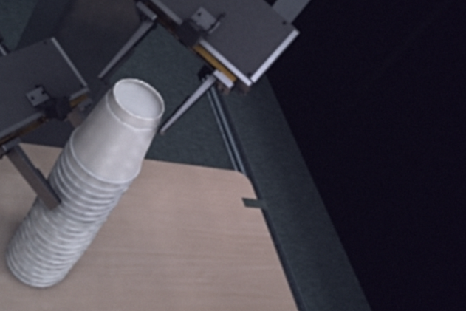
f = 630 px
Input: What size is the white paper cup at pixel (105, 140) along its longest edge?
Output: 12 cm
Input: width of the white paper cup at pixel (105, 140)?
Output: 7 cm
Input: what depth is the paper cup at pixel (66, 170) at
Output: 71 cm
